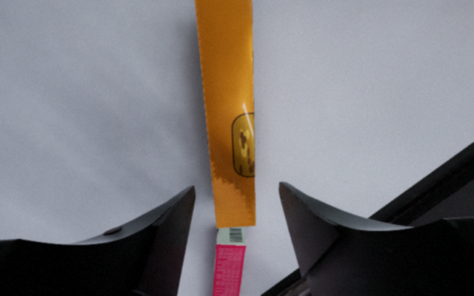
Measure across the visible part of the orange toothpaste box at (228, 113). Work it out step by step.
Actual size ~ 3.9 cm
Edges: (205, 114), (253, 112)
Apparent size = sqrt((253 - 205)**2 + (114 - 112)**2) = 48 px
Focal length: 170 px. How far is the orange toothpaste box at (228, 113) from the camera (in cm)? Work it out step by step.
Distance from the camera = focal length * actual size / apparent size = 170 * 3.9 / 48 = 13.8 cm
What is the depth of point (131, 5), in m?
0.153
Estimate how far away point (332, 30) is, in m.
0.164
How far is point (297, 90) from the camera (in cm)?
17.8
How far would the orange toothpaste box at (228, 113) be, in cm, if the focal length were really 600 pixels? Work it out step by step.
Distance from the camera = focal length * actual size / apparent size = 600 * 3.9 / 48 = 48.8 cm
